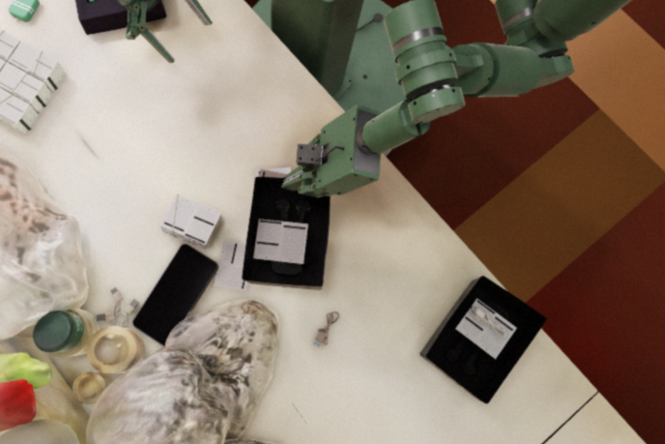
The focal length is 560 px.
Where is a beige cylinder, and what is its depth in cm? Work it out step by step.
Location: (106, 354)
Endpoints: (86, 350), (145, 350)
Apparent size = 145 − 86 = 59 px
True size ≈ 9.8 cm
Depth = focal length × true size / apparent size = 560 × 9.8 / 59 = 93.0 cm
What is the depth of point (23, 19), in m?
1.12
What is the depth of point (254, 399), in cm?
94.6
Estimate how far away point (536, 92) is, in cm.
185.8
